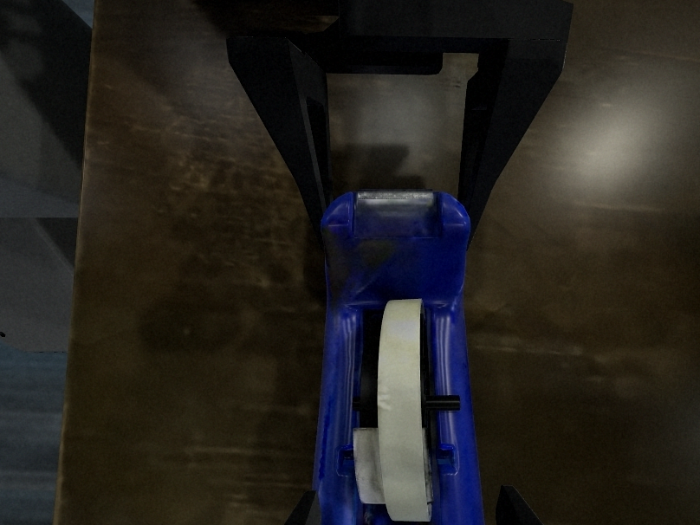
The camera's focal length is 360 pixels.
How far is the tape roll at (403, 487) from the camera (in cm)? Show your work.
Actual size ≈ 6.3 cm
Opposite edges: (386, 505), (424, 314)
Apparent size = √((424 - 386)² + (505 - 314)²) = 195 px
Depth = focal length × actual size / apparent size = 360 × 6.3 / 195 = 11.6 cm
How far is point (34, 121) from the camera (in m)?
0.27
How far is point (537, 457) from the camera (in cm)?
22.7
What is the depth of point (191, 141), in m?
0.22
